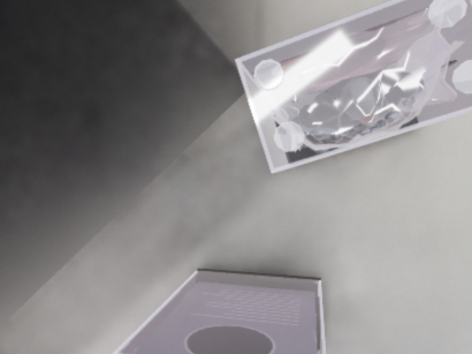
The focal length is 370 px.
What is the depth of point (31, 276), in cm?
20.0
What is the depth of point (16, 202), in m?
0.120
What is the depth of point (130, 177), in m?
0.185
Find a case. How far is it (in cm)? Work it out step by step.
Location: (440, 72)
Endpoints: (352, 13), (392, 135)
Span in the image = √((392 - 352)² + (135 - 13)²) = 128 px
Actual span ≈ 4.6 cm
Distance from the camera = focal length · actual span / span in the image = 370 · 4.6 / 128 = 13.3 cm
